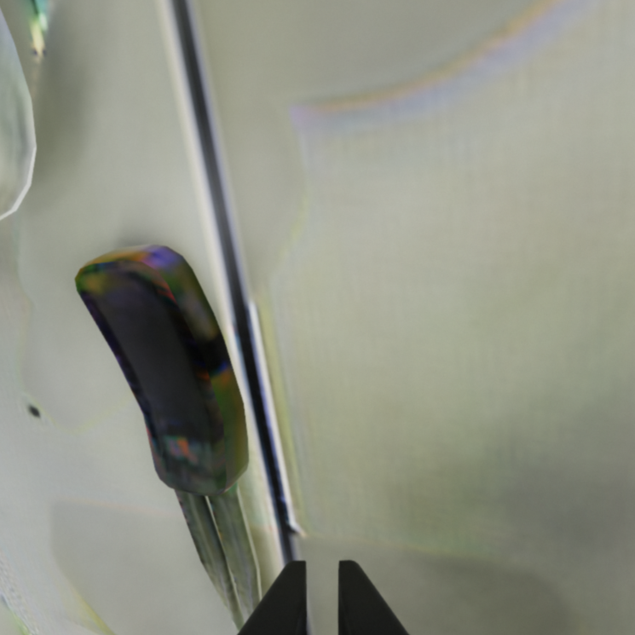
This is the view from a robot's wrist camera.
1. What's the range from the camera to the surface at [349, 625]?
87 millimeters
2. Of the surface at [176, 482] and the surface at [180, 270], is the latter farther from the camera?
nope
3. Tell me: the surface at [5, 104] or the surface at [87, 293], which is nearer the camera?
the surface at [5, 104]
